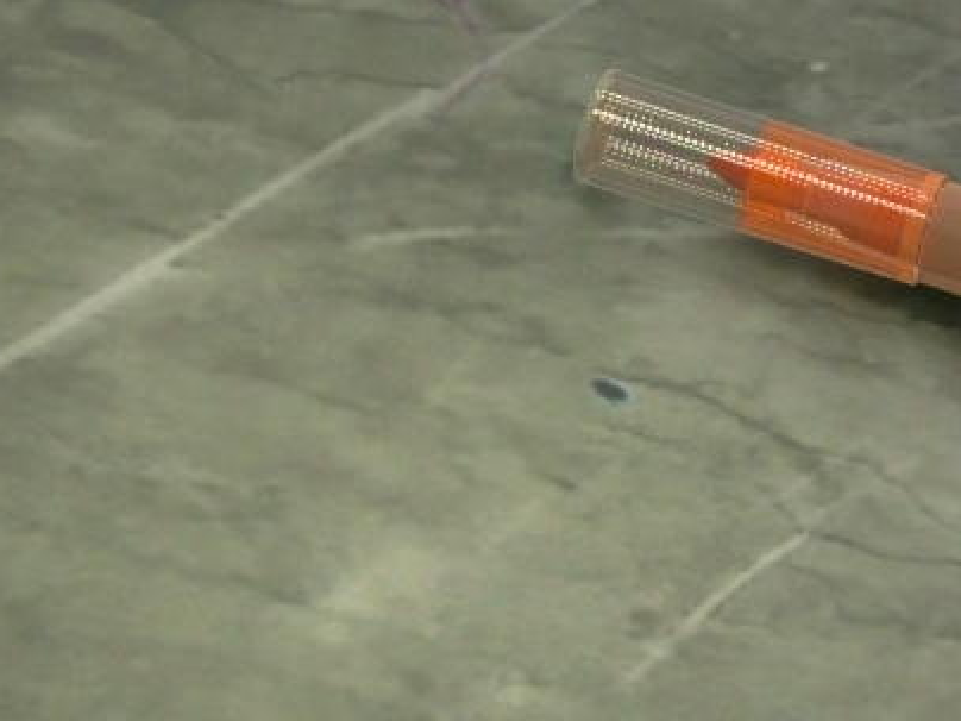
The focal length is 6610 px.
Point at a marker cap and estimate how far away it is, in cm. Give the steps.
Location: (714, 177)
Edges: (583, 121), (922, 229)
Size in pixels = sqrt((922 - 583)^2 + (229 - 121)^2) = 356 px
Actual size: about 3.9 cm
Distance from the camera = focal length * actual size / size in pixels = 6610 * 3.9 / 356 = 72.4 cm
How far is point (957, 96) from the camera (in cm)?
75.3
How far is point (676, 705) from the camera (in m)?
0.678
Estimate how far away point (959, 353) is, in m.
0.720
